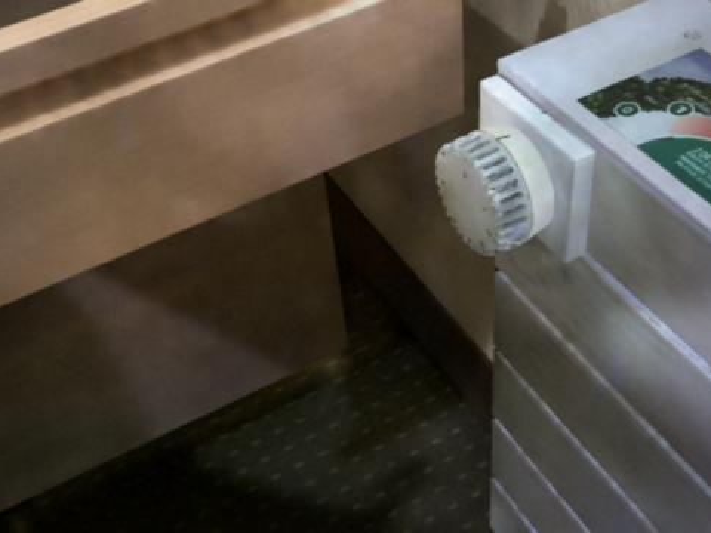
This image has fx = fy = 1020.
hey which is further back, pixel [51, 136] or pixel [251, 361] pixel [251, 361]
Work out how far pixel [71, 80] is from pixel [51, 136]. 2.8cm
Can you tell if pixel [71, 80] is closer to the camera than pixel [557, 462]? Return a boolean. true
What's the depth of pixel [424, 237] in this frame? 102.3cm
